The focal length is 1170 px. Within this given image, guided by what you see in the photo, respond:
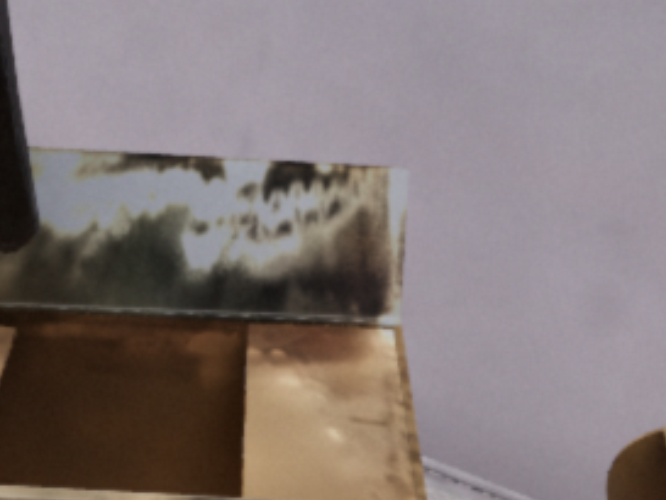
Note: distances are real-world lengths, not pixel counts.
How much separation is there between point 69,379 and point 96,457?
3.4 cm

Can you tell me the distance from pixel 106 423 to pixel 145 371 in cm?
2.4

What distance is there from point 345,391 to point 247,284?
4.5 centimetres

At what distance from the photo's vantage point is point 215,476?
0.382m

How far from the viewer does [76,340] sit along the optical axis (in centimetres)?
34.4

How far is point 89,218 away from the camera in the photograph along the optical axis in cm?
34.0

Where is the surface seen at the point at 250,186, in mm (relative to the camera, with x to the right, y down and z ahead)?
(-25, -19, 349)

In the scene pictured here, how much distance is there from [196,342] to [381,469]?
7.6 cm

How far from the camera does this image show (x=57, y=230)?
0.338m

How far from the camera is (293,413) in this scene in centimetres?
31.9

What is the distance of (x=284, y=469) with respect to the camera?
300mm

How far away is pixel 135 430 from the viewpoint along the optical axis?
14.45 inches

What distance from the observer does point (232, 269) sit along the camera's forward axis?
0.348 m

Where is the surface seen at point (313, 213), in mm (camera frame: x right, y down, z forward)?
(-6, -11, 353)

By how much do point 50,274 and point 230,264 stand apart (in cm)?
5.3

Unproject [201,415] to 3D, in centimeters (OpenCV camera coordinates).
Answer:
(-4.1, 5.2, 36.7)

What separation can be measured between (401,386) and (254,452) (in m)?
0.052

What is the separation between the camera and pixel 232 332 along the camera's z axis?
0.351 metres
